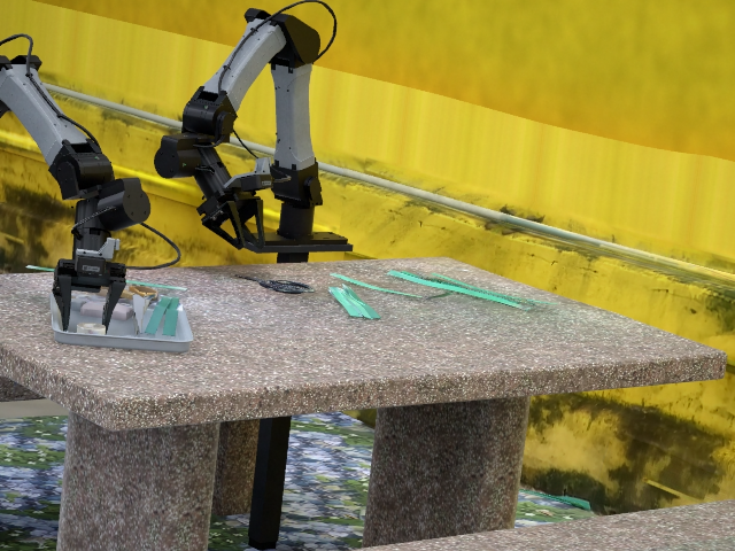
estimated depth of the black scissors located at column 283, row 288: 4.10 meters
estimated depth of the surface at column 278, row 188: 4.42 meters
estimated depth of the surface at column 36, row 136: 3.72 meters
estimated depth of the surface at column 86, row 285: 3.67 meters
